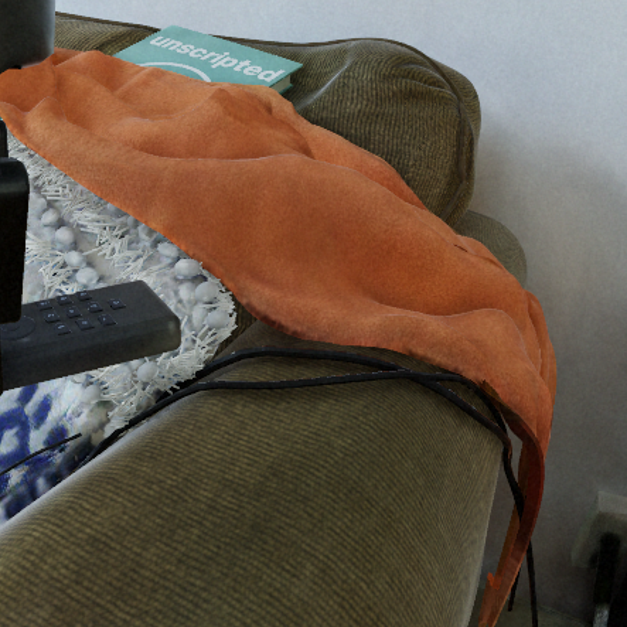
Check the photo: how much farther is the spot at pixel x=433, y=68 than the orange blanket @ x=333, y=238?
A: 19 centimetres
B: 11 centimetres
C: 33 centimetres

A

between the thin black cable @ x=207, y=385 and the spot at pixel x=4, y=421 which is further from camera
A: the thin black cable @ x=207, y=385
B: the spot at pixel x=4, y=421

B

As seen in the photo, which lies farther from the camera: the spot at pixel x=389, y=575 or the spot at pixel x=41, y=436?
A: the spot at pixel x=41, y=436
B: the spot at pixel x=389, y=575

A

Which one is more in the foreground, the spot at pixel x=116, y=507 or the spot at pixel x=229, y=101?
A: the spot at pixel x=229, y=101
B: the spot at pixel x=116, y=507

B

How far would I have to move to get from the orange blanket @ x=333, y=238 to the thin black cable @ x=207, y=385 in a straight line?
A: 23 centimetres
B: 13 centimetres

B

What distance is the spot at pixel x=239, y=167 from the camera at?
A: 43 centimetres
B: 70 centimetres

A

